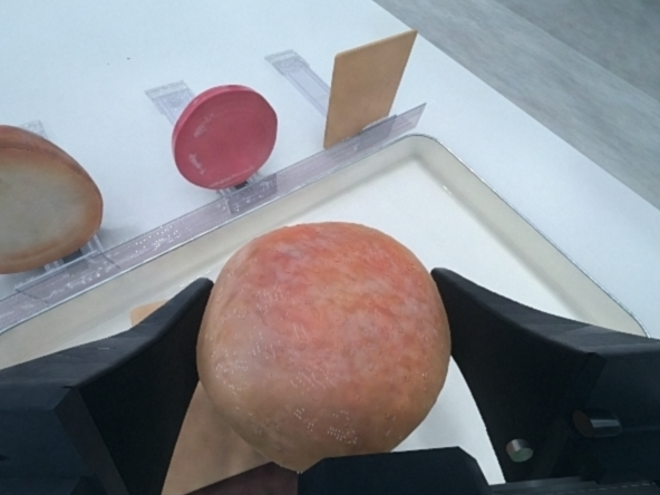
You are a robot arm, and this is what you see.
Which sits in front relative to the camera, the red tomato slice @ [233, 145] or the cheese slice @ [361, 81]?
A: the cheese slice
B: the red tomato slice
B: the red tomato slice
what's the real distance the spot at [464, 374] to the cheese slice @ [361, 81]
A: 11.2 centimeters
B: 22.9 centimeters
B: 22.9 centimeters
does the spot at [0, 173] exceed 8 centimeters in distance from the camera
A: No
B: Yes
B: Yes
